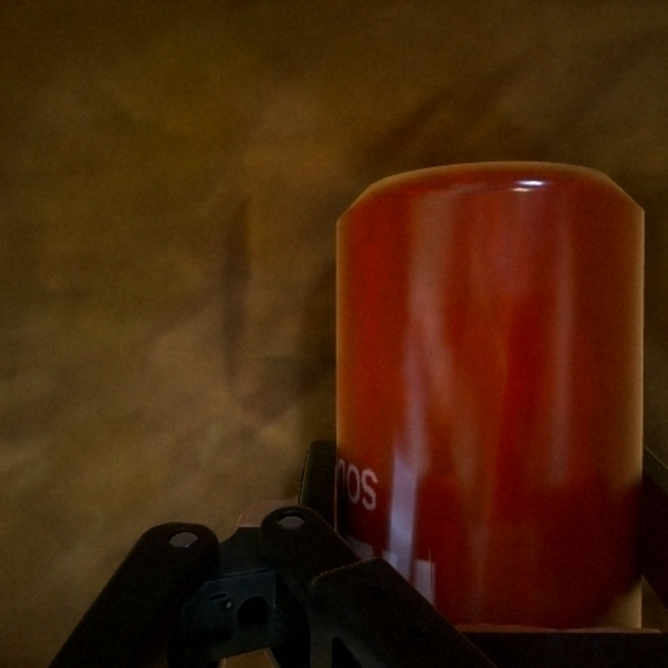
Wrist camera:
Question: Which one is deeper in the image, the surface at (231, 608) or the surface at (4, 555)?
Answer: The surface at (4, 555).

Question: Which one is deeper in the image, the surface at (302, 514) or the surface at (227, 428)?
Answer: The surface at (227, 428).

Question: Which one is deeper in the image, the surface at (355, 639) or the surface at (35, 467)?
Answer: The surface at (35, 467).

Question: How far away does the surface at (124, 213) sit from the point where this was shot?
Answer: Around 14.3 cm.

